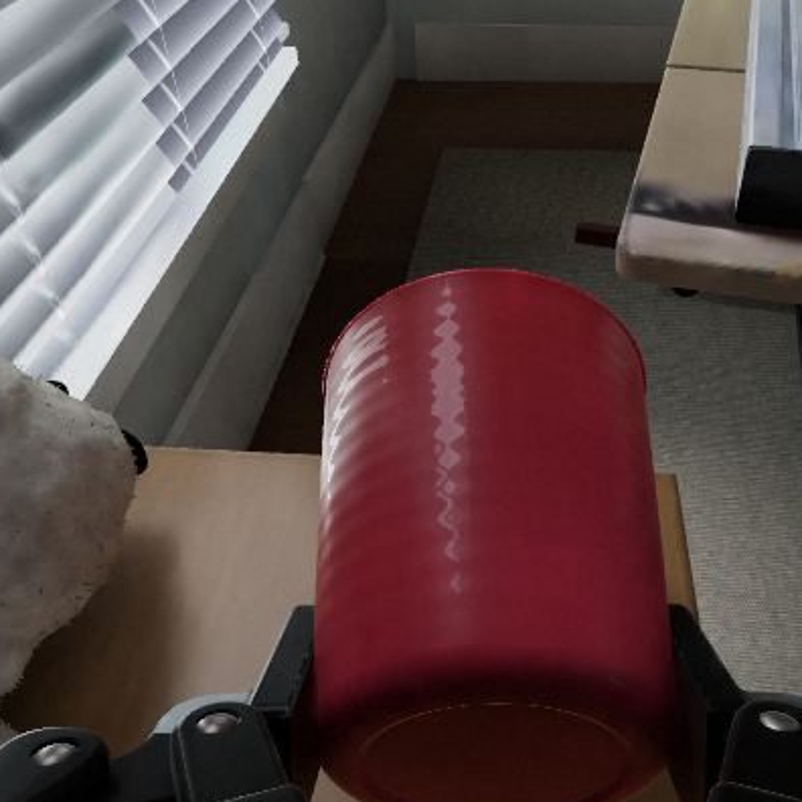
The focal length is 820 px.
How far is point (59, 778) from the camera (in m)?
0.094
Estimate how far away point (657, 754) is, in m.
0.122
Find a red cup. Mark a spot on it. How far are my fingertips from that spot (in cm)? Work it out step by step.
Where the fingertips would meet: at (488, 644), depth ≈ 15.5 cm
Red cup: at (533, 647), depth ≈ 11.0 cm
Ahead = object depth - fingertip depth = 11.0 - 15.5 = -4.5 cm
Right of the fingertips ≈ 0.5 cm
Down from the fingertips ≈ -1.7 cm
Straight-line distance = √(ahead² + right² + down²) = √((-4.5)² + 0.5² + (-1.7)²) = 4.8 cm
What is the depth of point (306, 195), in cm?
162.6
